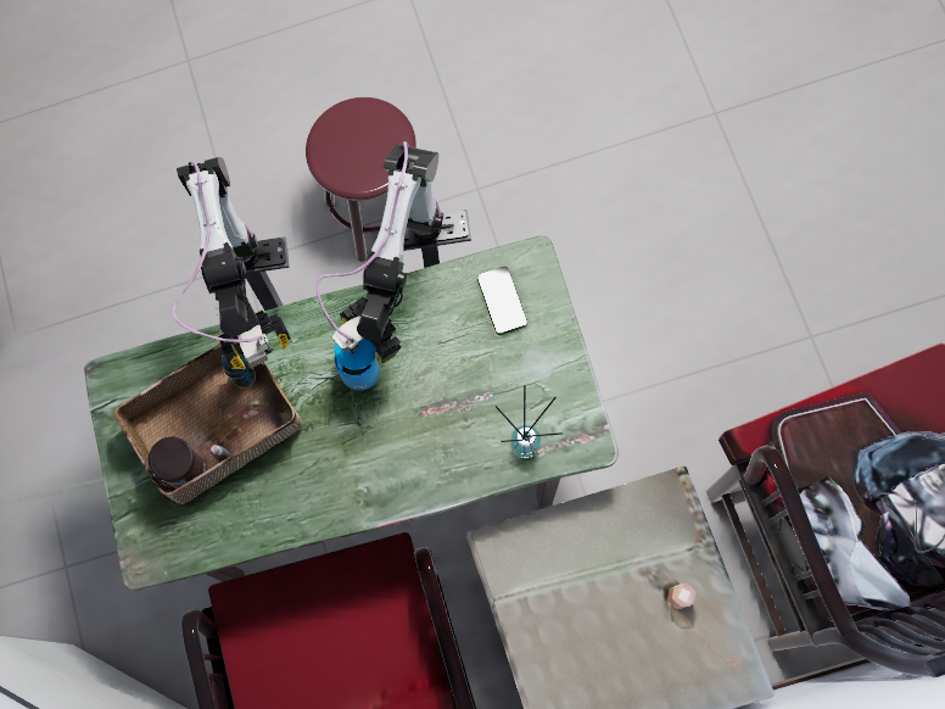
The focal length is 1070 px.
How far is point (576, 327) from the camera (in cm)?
257.0
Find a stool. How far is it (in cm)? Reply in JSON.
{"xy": [353, 139], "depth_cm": 309.4}
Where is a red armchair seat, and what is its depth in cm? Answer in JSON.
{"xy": [348, 680], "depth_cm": 270.3}
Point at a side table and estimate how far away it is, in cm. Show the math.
Location: (609, 590)
Opposite edges: (505, 652), (729, 578)
Size in the image = √((729 - 505)² + (652 - 578)²) = 236 px
Real size ≈ 55.7 cm
Depth = focal length · real size / size in the image = 1070 · 55.7 / 236 = 252.5 cm
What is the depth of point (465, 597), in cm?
319.2
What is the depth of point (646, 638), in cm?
252.5
